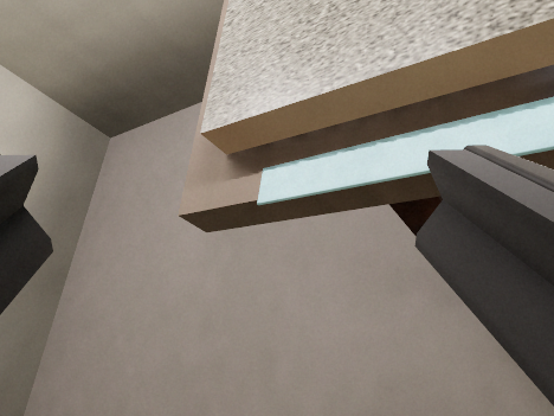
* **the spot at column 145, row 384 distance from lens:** 1.6 m.
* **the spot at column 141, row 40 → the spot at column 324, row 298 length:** 1.3 m.
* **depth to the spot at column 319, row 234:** 1.5 m.
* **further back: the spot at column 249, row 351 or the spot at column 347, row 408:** The spot at column 249, row 351.
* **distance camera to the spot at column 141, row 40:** 1.9 m.
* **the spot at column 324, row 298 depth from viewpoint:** 1.4 m.
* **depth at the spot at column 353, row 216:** 1.4 m.
